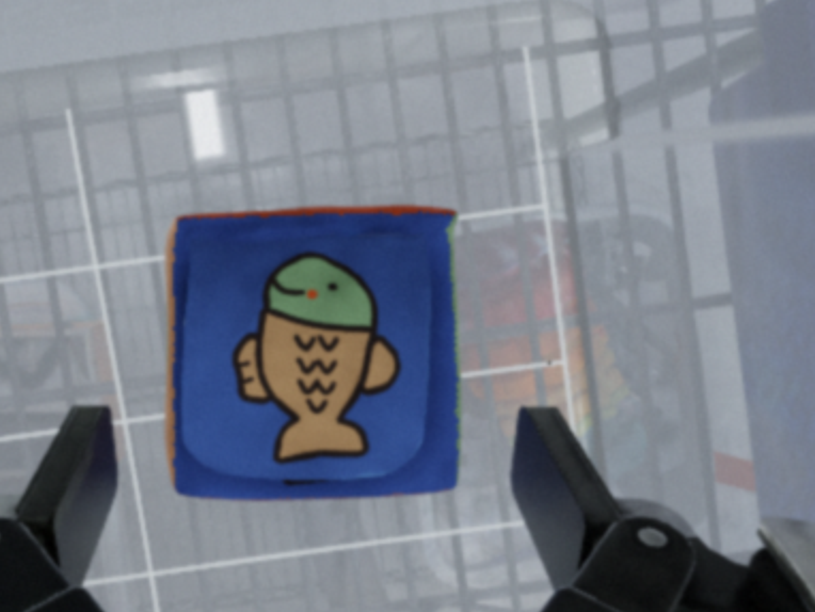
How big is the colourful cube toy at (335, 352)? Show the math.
Physical size ≈ 7.8 cm
Edge pixels: (166, 352), (458, 352)
Size in the image = 458 - 166 = 292 px
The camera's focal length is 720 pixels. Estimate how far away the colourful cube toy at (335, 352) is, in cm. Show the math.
Depth = focal length · physical size / size in the image = 720 · 7.8 / 292 = 19.2 cm
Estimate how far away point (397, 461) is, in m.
0.191
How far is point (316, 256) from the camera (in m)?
0.184
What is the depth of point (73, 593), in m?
0.092
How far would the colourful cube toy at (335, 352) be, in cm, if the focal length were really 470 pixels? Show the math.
Depth = focal length · physical size / size in the image = 470 · 7.8 / 292 = 12.6 cm
